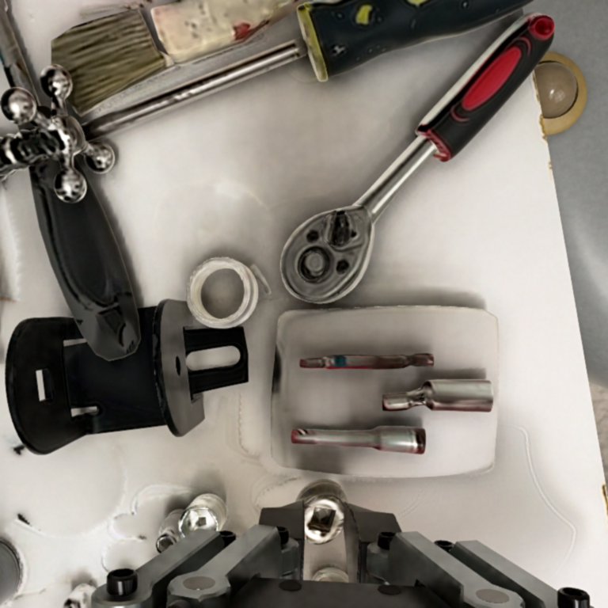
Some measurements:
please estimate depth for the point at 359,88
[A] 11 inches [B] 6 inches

A

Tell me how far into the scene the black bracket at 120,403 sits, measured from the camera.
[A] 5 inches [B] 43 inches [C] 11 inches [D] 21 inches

C

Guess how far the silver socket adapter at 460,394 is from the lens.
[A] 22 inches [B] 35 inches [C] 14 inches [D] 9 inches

D

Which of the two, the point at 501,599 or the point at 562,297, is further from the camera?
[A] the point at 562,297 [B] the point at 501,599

A

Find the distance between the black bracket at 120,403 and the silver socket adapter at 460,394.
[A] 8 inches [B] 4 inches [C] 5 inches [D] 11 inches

C

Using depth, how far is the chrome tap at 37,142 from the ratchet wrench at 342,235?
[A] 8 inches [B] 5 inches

B

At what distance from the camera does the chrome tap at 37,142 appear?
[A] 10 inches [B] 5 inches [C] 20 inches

A

